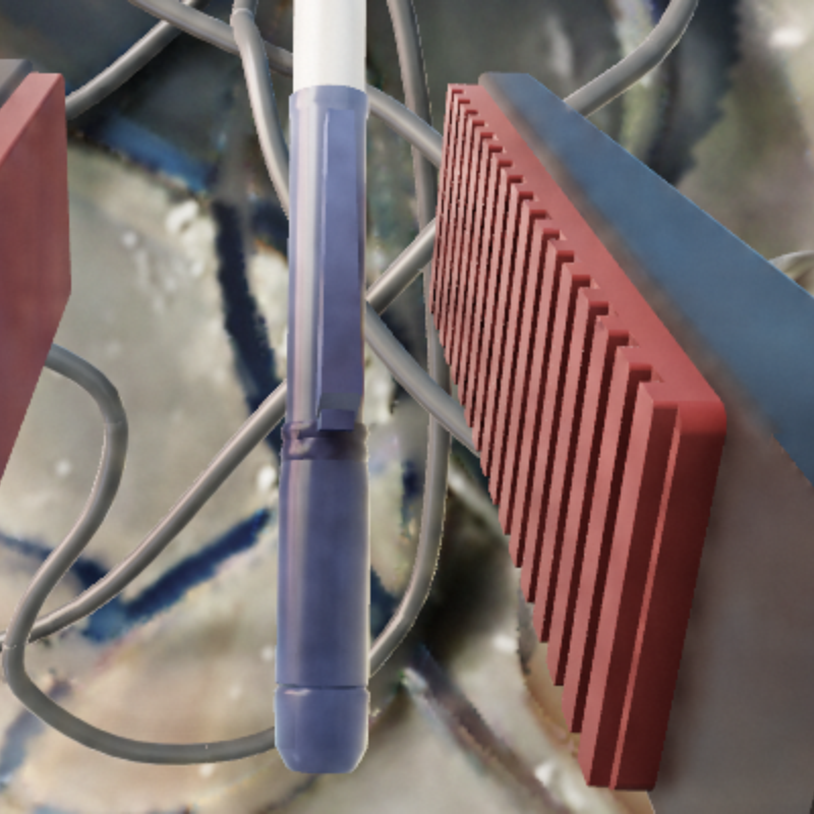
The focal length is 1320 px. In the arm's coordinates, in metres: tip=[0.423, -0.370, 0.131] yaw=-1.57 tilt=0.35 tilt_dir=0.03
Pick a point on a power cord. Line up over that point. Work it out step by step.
Power cord: at (100, 741)
Spot straight below the gripper: (254, 252)
Error right in the image ≈ -0.033 m
Error up in the image ≈ -0.115 m
Image right, in the arm's axes = (cos(yaw), sin(yaw)) = (cos(-1.57), sin(-1.57)) = (0.001, -1.000)
Image up, in the arm's axes = (-sin(yaw), cos(yaw)) = (1.000, 0.001)
Move = error right · image right + error up · image up = -0.033 · (0.001, -1.000) + (-0.115) · (1.000, 0.001) = (-0.115, 0.033) m
Target = tip + move = (0.423, -0.370) + (-0.115, 0.033) = (0.308, -0.337) m
Length of the move = √((-0.115)² + 0.033²) = 0.120 m
Lined up to begin with (within 0.02 m)? 0.120 ≥ 0.02, so no
